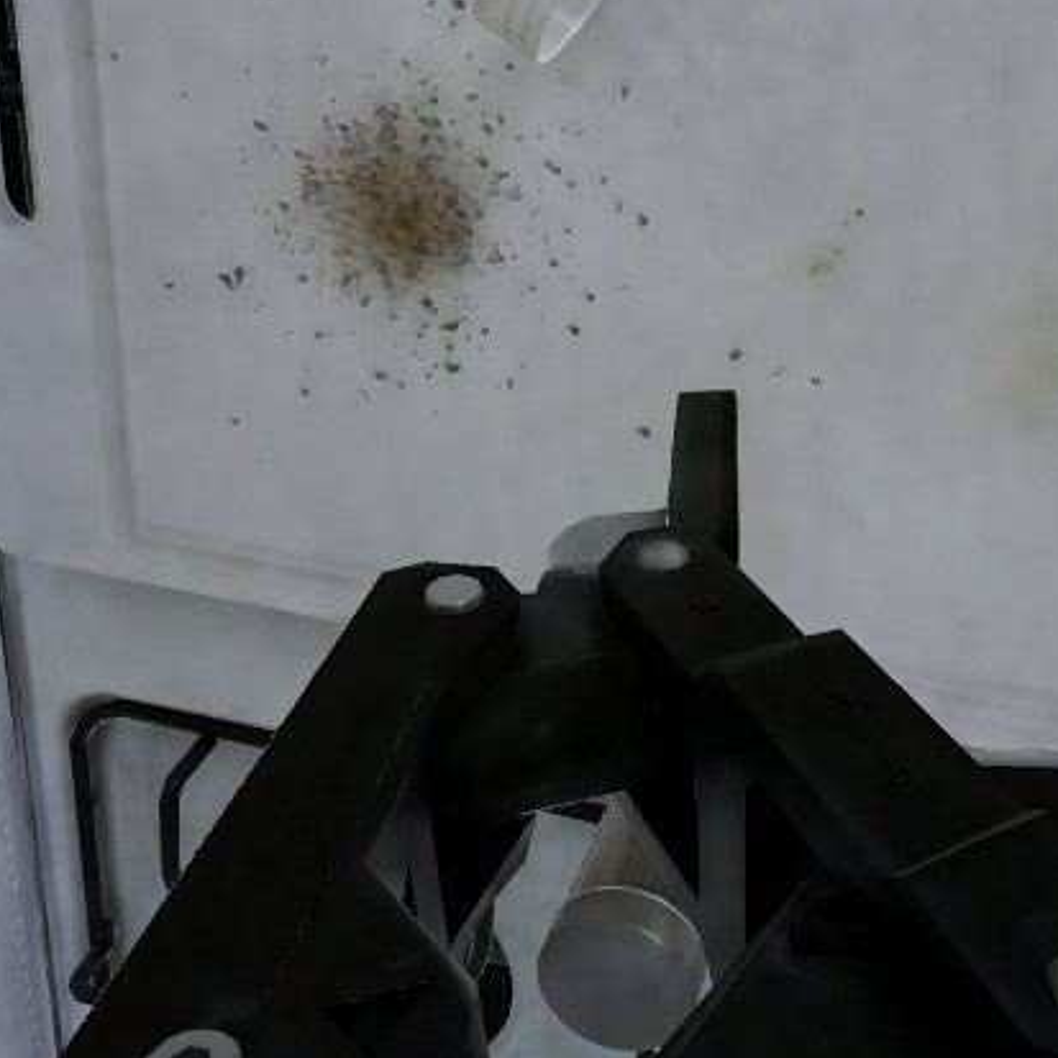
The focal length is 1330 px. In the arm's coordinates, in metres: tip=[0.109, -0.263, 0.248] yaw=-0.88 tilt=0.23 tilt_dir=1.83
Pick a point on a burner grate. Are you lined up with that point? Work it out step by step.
Burner grate: pixel (170, 869)
Spot straight below the gripper: (990, 199)
Gap right in the picture ≈ -0.264 m
Gap up in the picture ≈ -0.244 m
Picture right, in the arm's axes = (cos(yaw), sin(yaw)) = (cos(-0.88), sin(-0.88)) = (0.637, -0.771)
Picture up, in the arm's axes = (-sin(yaw), cos(yaw)) = (0.771, 0.637)
Move = gap right × picture right + gap up × picture up = -0.264 × (0.637, -0.771) + (-0.244) × (0.771, 0.637) = (-0.356, 0.048) m
Goal = tip + move = (0.109, -0.263) + (-0.356, 0.048) = (-0.247, -0.215) m
Distance to move = √((-0.356)² + 0.048²) = 0.359 m
Lined up (within 0.02 m)? 0.359 ≥ 0.02, so no
